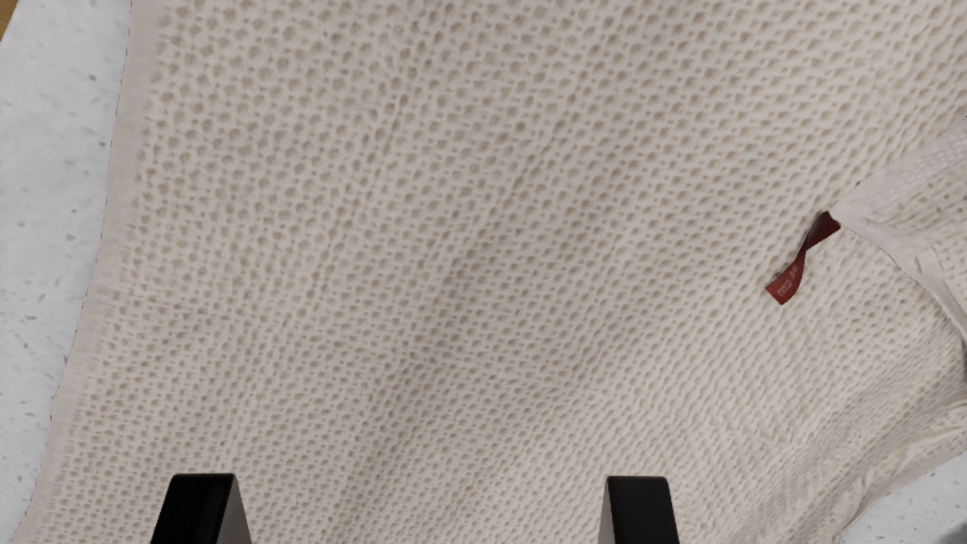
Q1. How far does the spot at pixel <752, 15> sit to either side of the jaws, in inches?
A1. 3.1 in to the right or so.

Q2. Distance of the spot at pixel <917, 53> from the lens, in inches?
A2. The spot at pixel <917, 53> sits about 10.5 in away.

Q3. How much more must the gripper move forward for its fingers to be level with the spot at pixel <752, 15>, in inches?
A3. That'd be 6.6 in.

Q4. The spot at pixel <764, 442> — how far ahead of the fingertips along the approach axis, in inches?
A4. 6.7 in ahead.

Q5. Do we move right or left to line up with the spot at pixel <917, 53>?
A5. Right.

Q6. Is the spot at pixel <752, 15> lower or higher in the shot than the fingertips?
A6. The spot at pixel <752, 15> is higher in the shot.

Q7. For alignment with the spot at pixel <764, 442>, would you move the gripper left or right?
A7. Hmm, right.

